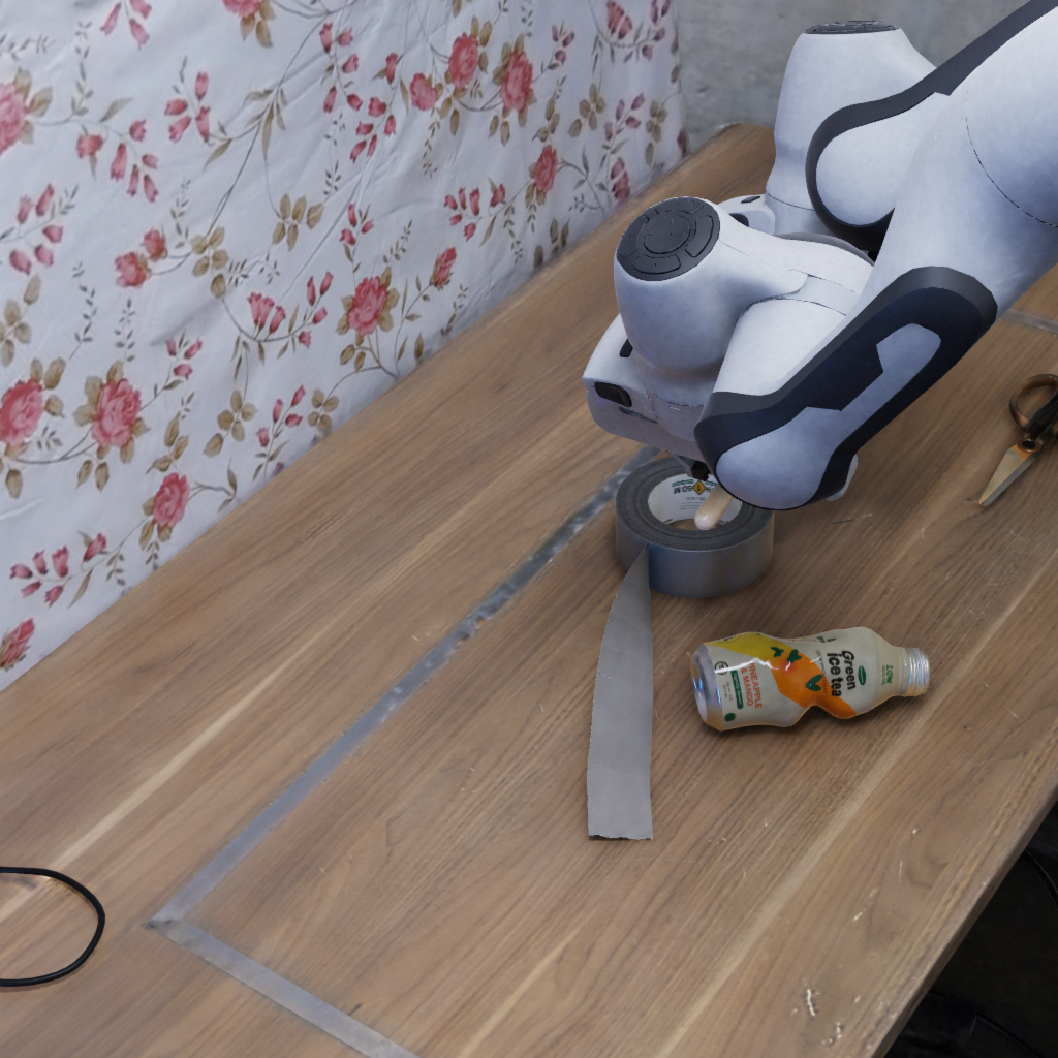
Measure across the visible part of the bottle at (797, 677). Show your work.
Physical span: about 18.0 cm
Opposite edges: (692, 684), (929, 669)
Span in pixels = sqrt((929 - 692)^2 + (684 - 669)^2) = 237 px
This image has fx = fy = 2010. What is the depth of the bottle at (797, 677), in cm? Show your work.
Depth = focal length * physical span / span in pixels = 2010 * 18.0 / 237 = 152.7 cm
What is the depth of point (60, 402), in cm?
154.4
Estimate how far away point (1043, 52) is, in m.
1.01
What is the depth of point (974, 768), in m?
1.49
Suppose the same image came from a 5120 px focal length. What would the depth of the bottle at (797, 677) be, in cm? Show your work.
Depth = focal length * physical span / span in pixels = 5120 * 18.0 / 237 = 388.9 cm
